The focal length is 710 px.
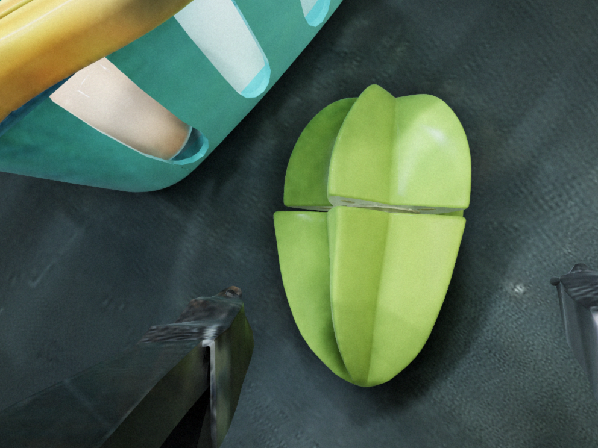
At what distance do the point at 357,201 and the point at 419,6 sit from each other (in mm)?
86

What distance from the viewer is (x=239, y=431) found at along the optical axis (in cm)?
20.5

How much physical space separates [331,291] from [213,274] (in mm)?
63

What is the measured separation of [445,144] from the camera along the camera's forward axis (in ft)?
0.566

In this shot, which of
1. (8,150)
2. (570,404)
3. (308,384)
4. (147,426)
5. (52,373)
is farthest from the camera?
(52,373)

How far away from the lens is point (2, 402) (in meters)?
0.230

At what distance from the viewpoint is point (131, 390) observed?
0.335 ft

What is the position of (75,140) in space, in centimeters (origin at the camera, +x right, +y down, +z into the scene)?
(-5.2, -2.0, 16.7)

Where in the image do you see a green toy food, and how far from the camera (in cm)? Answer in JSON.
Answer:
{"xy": [344, 268], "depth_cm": 16.6}

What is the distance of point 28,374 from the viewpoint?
0.756 ft

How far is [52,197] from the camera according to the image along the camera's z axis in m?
0.246

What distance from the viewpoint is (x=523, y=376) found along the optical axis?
0.187 meters

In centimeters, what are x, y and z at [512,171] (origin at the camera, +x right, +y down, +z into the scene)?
(6.1, -1.5, 20.2)

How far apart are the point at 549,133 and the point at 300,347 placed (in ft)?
0.308

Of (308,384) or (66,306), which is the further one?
(66,306)

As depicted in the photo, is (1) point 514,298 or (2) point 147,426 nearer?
(2) point 147,426

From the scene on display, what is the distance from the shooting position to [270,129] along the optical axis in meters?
0.228
